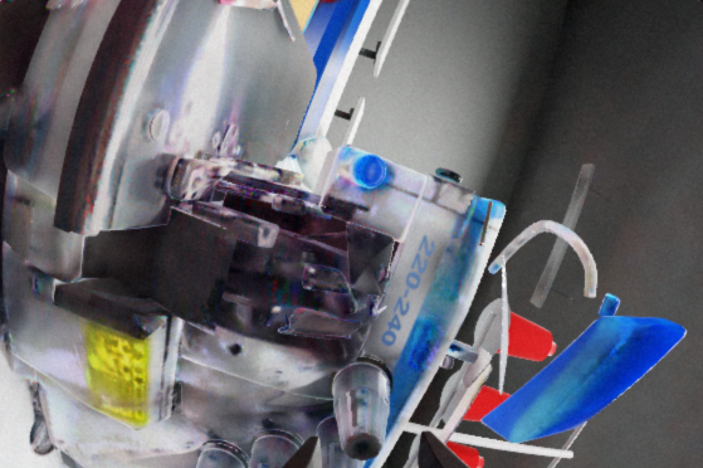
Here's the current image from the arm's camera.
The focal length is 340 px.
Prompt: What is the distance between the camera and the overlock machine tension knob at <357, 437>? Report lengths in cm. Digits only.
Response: 10.8

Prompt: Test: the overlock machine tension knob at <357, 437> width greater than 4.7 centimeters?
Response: No

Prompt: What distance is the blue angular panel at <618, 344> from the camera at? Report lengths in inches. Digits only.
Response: 5.2

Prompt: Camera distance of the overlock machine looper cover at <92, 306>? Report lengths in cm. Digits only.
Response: 10.9

